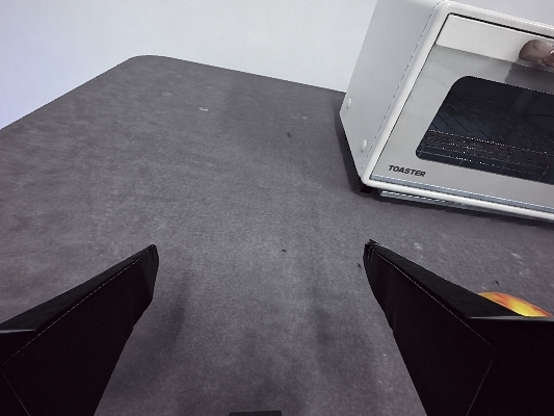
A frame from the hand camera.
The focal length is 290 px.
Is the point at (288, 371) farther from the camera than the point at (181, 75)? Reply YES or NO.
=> NO
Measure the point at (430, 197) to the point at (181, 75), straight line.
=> They're about 0.495 meters apart.
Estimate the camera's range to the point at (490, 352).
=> The depth is 0.066 meters.
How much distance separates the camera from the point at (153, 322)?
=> I'd say 0.197 meters.
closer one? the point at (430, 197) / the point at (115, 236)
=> The point at (115, 236), by the look of it.
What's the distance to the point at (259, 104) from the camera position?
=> Looks like 0.524 meters.
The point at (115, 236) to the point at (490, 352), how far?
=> About 0.258 meters, straight-line.
